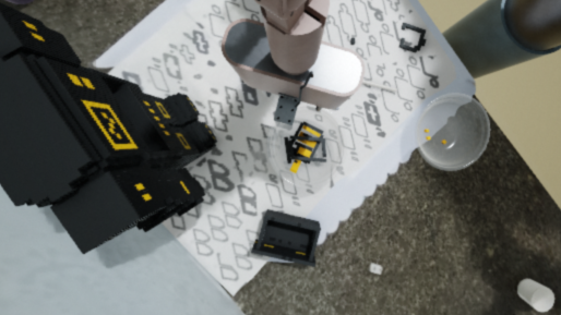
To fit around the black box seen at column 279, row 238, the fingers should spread 10.7 centimeters.
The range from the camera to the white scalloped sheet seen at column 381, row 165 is 56.8 centimeters.
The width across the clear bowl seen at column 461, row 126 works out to 15.6 centimeters.
